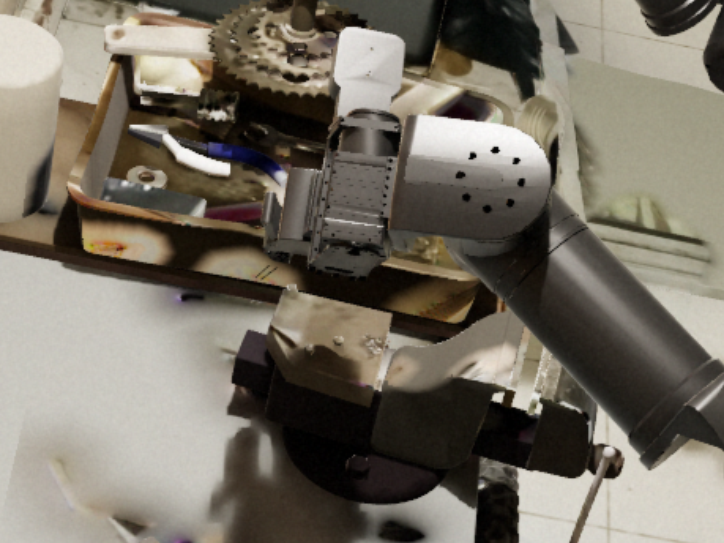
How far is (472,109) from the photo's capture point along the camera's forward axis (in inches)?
80.85

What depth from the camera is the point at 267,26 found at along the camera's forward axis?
6.454ft

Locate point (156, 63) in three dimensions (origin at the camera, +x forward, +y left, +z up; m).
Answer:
(2.068, 0.203, 0.206)

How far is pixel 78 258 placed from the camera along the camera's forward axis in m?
1.891

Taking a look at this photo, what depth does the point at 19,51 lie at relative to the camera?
1.822 meters

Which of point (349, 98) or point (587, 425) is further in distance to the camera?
point (587, 425)

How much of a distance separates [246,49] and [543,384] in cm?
47.5

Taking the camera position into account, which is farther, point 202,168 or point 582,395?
point 202,168

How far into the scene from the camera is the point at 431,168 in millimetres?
1312

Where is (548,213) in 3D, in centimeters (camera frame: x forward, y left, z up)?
(133.3, -11.9, 3.7)

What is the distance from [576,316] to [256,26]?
0.719m

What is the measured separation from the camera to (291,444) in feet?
5.737

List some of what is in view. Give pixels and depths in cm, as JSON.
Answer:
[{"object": "chainring crankset", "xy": [250, 44], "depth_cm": 193.9}]

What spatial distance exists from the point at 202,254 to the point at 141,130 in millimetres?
205

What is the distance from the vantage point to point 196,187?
1969 mm

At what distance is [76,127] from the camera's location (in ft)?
6.597

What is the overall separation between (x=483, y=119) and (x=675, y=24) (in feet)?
0.687
